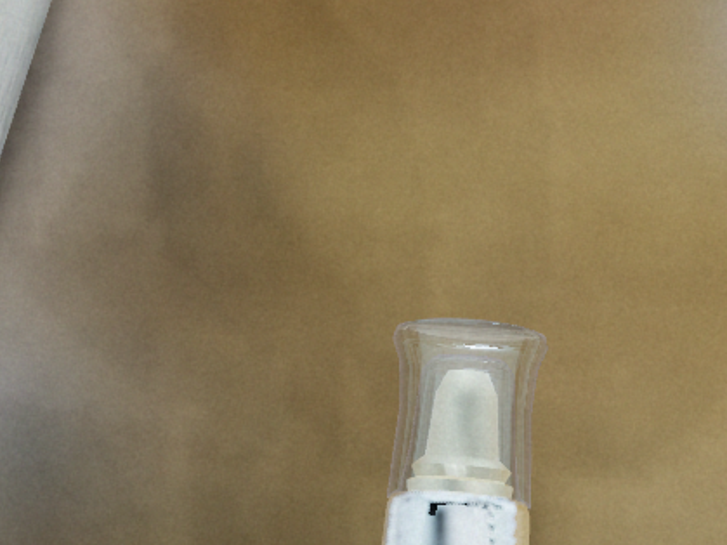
**Question:** Given 400 millimetres, is the point at 578,13 nearer the camera than that? Format: JSON
**Answer:** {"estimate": true}

**Question:** How much distance lies between the point at 143,311 and the point at 578,13, point to point in mm? Format: JSON
**Answer:** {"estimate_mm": 110}

**Question:** Quick sanity check: the point at 675,321 more than 400 millimetres out from the camera? Format: JSON
**Answer:** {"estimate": false}

**Question:** In three-dimensional space, how far apart are the point at 16,259 and the point at 269,195 in mm? Format: JSON
**Answer:** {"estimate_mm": 50}

**Question:** Report the depth value at the point at 16,259. Use mm. Format: JSON
**Answer:** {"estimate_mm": 305}

**Question:** Is the point at 191,188 more than 560 millimetres from where the picture was taken? Format: JSON
**Answer:** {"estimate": false}

**Question:** Along the viewing direction, how far away is the point at 143,311 in mm? Format: JSON
**Answer:** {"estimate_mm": 299}

**Question:** Work out how far the point at 602,174 is from the camera's viewpoint. Use mm. Format: JSON
**Answer:** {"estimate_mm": 308}

